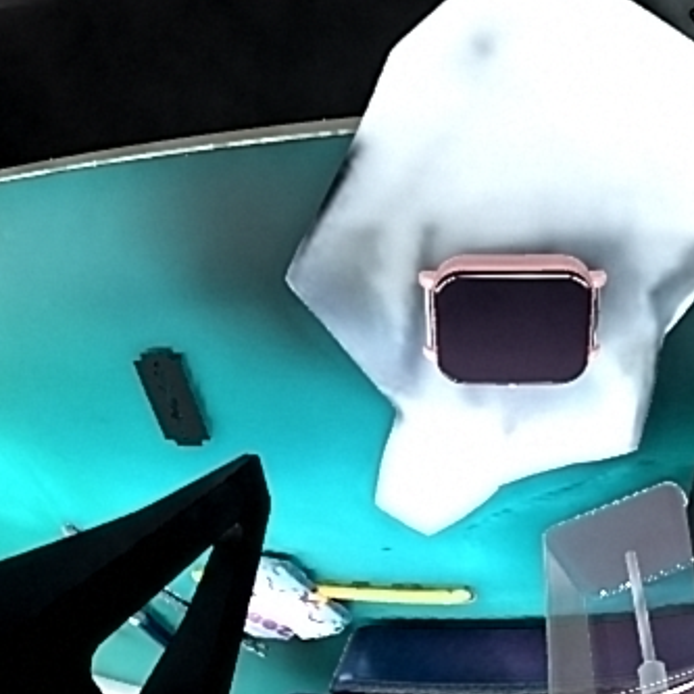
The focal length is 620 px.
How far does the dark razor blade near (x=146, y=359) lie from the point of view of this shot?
About 22.8 cm
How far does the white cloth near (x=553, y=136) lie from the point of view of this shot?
About 15.3 cm
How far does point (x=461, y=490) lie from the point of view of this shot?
About 21.8 cm
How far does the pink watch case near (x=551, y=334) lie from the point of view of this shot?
About 16.9 cm
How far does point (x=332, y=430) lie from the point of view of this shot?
About 22.8 cm
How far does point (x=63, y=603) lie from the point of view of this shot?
About 6.5 cm
